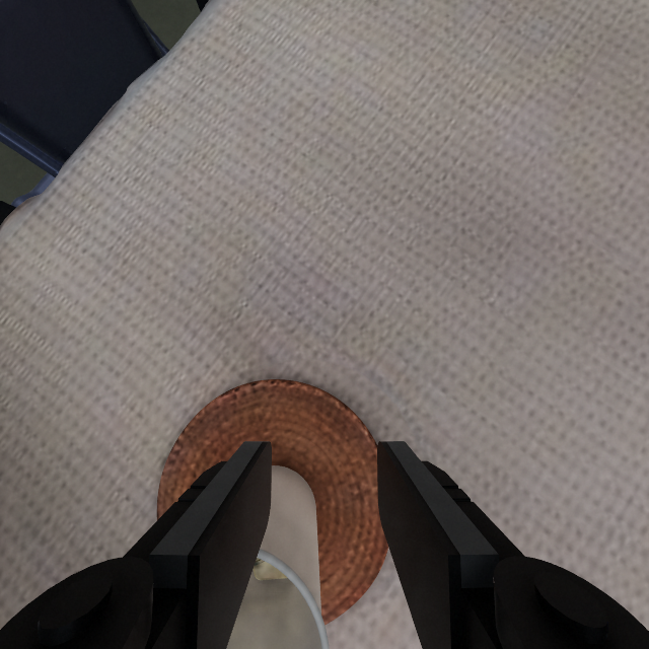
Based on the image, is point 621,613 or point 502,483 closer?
point 621,613

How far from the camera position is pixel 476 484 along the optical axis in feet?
0.515

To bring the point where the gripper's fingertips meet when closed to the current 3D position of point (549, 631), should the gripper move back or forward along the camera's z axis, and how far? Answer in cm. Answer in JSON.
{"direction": "back", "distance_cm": 3.9}

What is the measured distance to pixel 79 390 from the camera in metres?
0.170

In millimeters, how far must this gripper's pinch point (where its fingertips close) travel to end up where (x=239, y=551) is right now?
23

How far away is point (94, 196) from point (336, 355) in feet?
0.754

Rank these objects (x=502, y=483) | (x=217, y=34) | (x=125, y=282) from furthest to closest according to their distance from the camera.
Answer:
(x=217, y=34), (x=125, y=282), (x=502, y=483)

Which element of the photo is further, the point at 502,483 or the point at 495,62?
the point at 495,62

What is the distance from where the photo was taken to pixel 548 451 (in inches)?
6.23

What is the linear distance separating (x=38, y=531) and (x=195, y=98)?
0.344 m

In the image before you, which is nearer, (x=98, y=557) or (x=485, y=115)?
(x=98, y=557)

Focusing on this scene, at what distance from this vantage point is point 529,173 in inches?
7.06

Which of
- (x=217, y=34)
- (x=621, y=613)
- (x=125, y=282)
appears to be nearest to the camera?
(x=621, y=613)

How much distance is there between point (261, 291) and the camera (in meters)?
0.174

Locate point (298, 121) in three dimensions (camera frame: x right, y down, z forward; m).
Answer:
(-0.021, -0.165, 0.188)

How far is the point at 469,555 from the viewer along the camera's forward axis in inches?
1.18

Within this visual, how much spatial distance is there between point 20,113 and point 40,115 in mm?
15

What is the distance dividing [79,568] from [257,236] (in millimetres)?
260

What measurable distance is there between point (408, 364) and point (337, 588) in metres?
0.148

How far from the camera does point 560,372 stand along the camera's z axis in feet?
0.536

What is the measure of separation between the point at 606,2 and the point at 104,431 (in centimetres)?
52.4

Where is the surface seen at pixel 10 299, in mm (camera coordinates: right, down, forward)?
(-241, -19, 178)

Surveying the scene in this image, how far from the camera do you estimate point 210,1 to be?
20.6 centimetres

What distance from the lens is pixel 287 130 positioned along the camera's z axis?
0.616 ft

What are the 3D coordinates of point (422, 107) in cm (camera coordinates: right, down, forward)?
(7.9, -17.5, 18.7)

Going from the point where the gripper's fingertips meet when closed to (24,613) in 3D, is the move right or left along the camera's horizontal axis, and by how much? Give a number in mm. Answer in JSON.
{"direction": "left", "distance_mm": 29}

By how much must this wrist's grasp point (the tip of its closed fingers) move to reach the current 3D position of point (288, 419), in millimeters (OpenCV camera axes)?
(-24, 21, 97)
